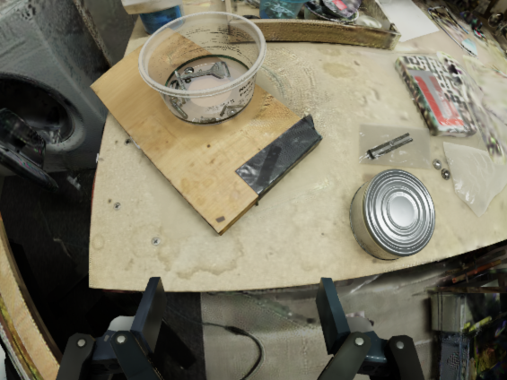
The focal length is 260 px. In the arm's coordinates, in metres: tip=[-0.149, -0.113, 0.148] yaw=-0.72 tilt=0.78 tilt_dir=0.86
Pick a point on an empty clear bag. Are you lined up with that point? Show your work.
Empty clear bag: at (467, 175)
Going straight down, the gripper lands at: (243, 274)
Offset right in the image ≈ 0.286 m
Offset up in the image ≈ 0.099 m
Image right, in the arm's axes = (cos(yaw), sin(yaw)) = (cos(-0.72), sin(-0.72)) = (0.752, -0.659)
Image up, in the arm's axes = (-sin(yaw), cos(yaw)) = (0.659, 0.752)
Move = offset right * image right + offset up * image up = 0.286 * (0.752, -0.659) + 0.099 * (0.659, 0.752) = (0.280, -0.114) m
Goal = tip + move = (-0.149, -0.113) + (0.280, -0.114) = (0.131, -0.227) m
Length of the move = sqrt(0.280^2 + (-0.114)^2) = 0.302 m
Lined up (within 0.02 m)? 0.302 >= 0.02, so no
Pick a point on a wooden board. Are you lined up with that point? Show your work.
Wooden board: at (219, 177)
Going straight down, the gripper lands at: (243, 274)
Offset right in the image ≈ -0.022 m
Offset up in the image ≈ 0.086 m
Image right, in the arm's axes = (cos(yaw), sin(yaw)) = (cos(-0.72), sin(-0.72)) = (0.752, -0.659)
Image up, in the arm's axes = (-sin(yaw), cos(yaw)) = (0.659, 0.752)
Move = offset right * image right + offset up * image up = -0.022 * (0.752, -0.659) + 0.086 * (0.659, 0.752) = (0.040, 0.079) m
Goal = tip + move = (-0.149, -0.113) + (0.040, 0.079) = (-0.109, -0.034) m
Length of the move = sqrt(0.040^2 + 0.079^2) = 0.089 m
Lined up (within 0.02 m)? 0.089 >= 0.02, so no
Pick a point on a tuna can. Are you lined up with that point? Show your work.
Tuna can: at (388, 211)
Going straight down, the gripper lands at: (243, 274)
Offset right in the image ≈ 0.131 m
Offset up in the image ≈ 0.050 m
Image right, in the arm's axes = (cos(yaw), sin(yaw)) = (cos(-0.72), sin(-0.72)) = (0.752, -0.659)
Image up, in the arm's axes = (-sin(yaw), cos(yaw)) = (0.659, 0.752)
Move = offset right * image right + offset up * image up = 0.131 * (0.752, -0.659) + 0.050 * (0.659, 0.752) = (0.131, -0.049) m
Goal = tip + move = (-0.149, -0.113) + (0.131, -0.049) = (-0.018, -0.162) m
Length of the move = sqrt(0.131^2 + (-0.049)^2) = 0.140 m
Lined up (within 0.02 m)? 0.140 >= 0.02, so no
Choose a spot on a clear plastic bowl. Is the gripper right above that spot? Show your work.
Clear plastic bowl: at (177, 38)
Going straight down, the gripper lands at: (243, 274)
Offset right in the image ≈ -0.070 m
Offset up in the image ≈ 0.224 m
Image right, in the arm's axes = (cos(yaw), sin(yaw)) = (cos(-0.72), sin(-0.72)) = (0.752, -0.659)
Image up, in the arm's axes = (-sin(yaw), cos(yaw)) = (0.659, 0.752)
Move = offset right * image right + offset up * image up = -0.070 * (0.752, -0.659) + 0.224 * (0.659, 0.752) = (0.095, 0.215) m
Goal = tip + move = (-0.149, -0.113) + (0.095, 0.215) = (-0.054, 0.102) m
Length of the move = sqrt(0.095^2 + 0.215^2) = 0.235 m
Lined up (within 0.02 m)? 0.235 >= 0.02, so no
